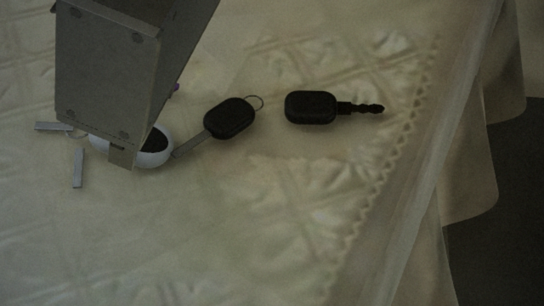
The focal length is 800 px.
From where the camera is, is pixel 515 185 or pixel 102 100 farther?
pixel 515 185

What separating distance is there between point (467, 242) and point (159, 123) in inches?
19.67

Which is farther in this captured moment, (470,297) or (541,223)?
(541,223)

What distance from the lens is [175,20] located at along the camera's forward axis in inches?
13.24

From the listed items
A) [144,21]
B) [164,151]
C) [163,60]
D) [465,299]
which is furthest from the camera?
[465,299]

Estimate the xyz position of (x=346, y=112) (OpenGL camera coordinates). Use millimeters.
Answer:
(50, 27, -534)

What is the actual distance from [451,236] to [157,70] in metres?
0.634

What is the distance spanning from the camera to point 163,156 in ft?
1.655

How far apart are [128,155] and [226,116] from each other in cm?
8.7

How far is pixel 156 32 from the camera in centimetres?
31.7

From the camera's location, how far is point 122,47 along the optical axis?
0.325 metres

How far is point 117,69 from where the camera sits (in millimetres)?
337

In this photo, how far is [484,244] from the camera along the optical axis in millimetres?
903

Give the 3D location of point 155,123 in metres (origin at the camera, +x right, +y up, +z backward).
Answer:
(-0.075, 0.019, -0.517)

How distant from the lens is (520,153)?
3.235 ft

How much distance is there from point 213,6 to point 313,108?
127 millimetres

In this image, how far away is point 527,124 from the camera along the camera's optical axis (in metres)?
1.016
